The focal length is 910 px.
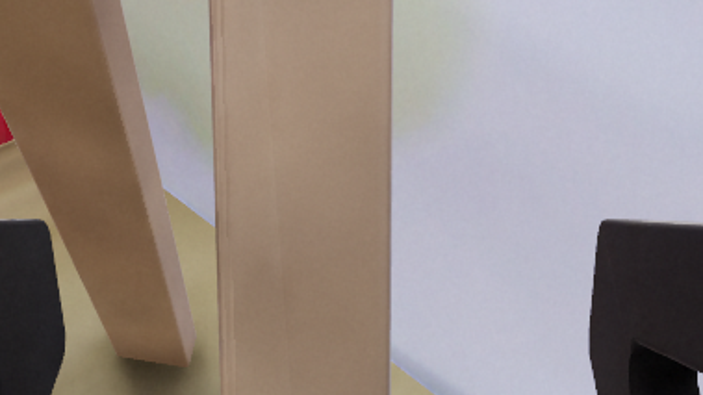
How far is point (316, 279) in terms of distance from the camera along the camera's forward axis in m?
0.10

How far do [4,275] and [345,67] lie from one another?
37 mm

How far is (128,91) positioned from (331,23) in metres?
0.08

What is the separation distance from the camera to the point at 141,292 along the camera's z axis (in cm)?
22.6

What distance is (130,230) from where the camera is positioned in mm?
195

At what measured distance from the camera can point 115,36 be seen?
146 millimetres

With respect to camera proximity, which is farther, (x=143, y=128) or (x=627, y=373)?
(x=143, y=128)

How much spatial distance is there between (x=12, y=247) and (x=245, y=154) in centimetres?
2.4

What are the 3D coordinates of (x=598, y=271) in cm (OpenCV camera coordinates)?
(2.3, 0.7, 8.5)

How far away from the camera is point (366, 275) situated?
9.5 cm

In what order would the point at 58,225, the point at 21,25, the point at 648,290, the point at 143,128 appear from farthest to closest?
the point at 58,225
the point at 143,128
the point at 21,25
the point at 648,290

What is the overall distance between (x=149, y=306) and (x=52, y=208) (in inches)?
1.99

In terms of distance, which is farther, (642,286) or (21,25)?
(21,25)

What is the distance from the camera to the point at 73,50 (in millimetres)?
141

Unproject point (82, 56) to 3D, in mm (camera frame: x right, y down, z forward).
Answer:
(-41, -22, 142)

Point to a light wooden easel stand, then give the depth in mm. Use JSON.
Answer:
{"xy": [327, 188], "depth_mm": 94}

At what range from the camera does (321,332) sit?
3.80 inches

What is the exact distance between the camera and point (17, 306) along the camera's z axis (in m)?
0.08
